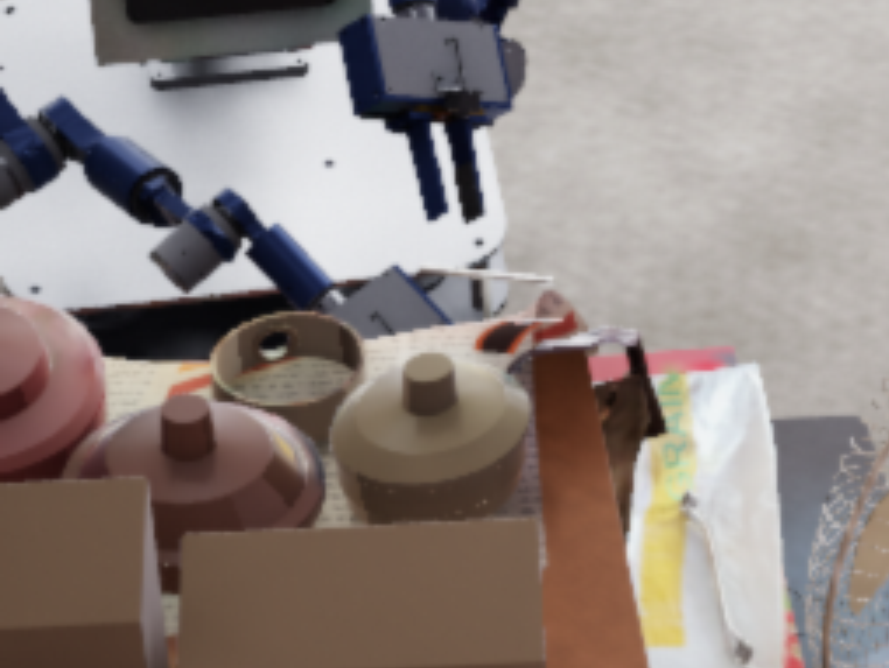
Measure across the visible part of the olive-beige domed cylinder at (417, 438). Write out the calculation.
Real size ≈ 15.9 cm
Edge pixels: (329, 438), (528, 438)
Apparent size = 528 - 329 = 199 px
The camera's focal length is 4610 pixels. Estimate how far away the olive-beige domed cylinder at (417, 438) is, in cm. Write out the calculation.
Depth = focal length · real size / apparent size = 4610 · 15.9 / 199 = 368.3 cm
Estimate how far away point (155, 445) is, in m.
3.640
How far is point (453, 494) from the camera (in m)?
3.671
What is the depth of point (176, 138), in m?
4.854
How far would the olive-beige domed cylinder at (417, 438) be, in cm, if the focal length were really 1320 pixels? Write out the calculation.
Depth = focal length · real size / apparent size = 1320 · 15.9 / 199 = 105.5 cm
